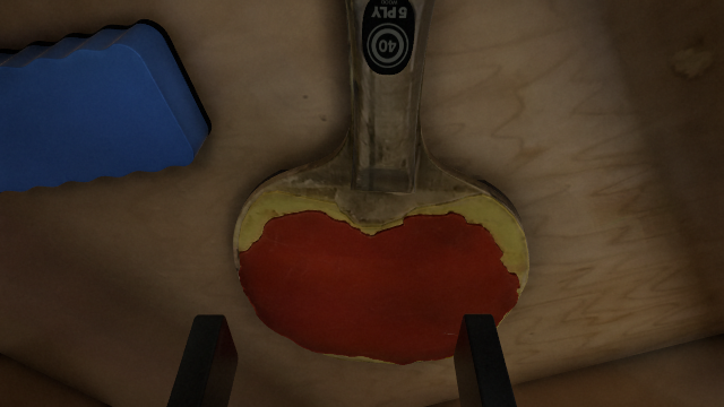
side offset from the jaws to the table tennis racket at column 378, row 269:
12 millimeters to the right
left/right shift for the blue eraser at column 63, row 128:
110 millimeters to the left
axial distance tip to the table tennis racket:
81 millimeters
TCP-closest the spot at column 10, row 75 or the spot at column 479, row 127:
The spot at column 479, row 127
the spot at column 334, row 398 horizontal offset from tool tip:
17 millimeters to the left
